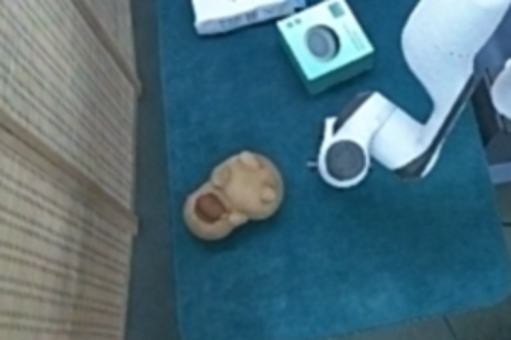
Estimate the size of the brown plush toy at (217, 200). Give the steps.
Real size ≈ 21.8 cm
Opposite edges: (183, 216), (280, 173)
Size in pixels = √((280 − 183)² + (216 − 173)²) = 106 px
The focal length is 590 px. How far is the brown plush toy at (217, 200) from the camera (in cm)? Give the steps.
Depth = focal length × real size ÷ size in pixels = 590 × 21.8 ÷ 106 = 121.3 cm
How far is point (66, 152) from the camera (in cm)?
147.9
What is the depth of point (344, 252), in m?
1.262
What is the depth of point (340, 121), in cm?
103.0
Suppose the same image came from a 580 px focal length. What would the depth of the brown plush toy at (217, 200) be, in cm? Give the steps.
Depth = focal length × real size ÷ size in pixels = 580 × 21.8 ÷ 106 = 119.3 cm
